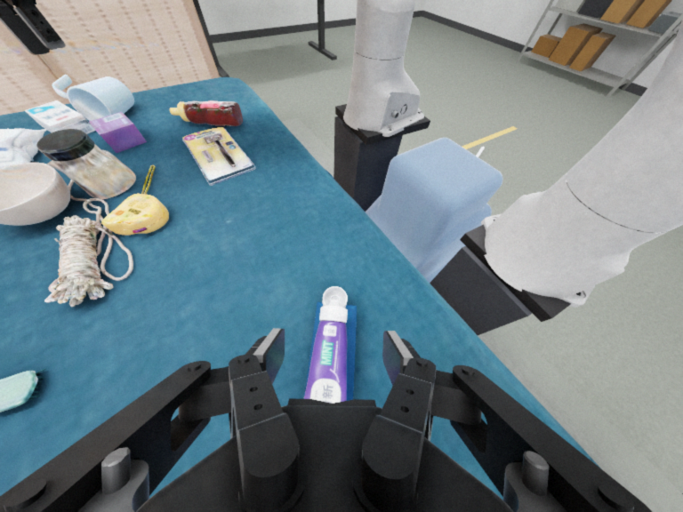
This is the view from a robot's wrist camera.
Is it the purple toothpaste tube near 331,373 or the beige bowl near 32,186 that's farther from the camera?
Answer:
Looks like the beige bowl.
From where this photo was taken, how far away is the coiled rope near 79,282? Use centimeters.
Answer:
I'd say 28.7 cm.
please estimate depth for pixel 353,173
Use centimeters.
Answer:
It's 64.8 cm away.
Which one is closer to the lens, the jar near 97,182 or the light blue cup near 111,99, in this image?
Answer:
Looks like the jar.
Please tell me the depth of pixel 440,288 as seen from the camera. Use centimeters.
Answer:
Approximately 49.1 cm.
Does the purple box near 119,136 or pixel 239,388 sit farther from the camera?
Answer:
The purple box near 119,136 is the farther one.
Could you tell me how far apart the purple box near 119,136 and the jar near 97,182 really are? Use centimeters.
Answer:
Approximately 16.5 cm.
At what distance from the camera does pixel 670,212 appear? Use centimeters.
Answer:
Roughly 20.0 cm.
